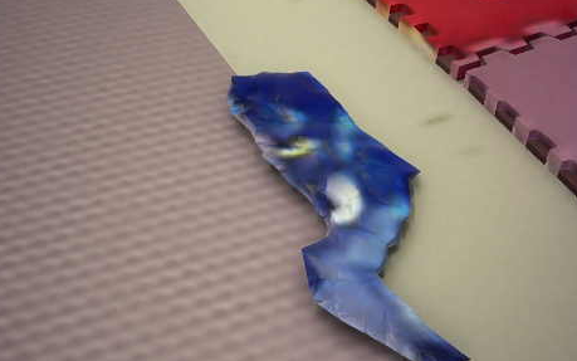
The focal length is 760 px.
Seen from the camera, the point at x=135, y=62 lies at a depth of 42.6 cm.
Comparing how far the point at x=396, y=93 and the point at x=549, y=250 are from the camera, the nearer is the point at x=549, y=250.
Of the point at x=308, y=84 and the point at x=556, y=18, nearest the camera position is the point at x=308, y=84.
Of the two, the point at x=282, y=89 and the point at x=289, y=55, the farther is the point at x=289, y=55.
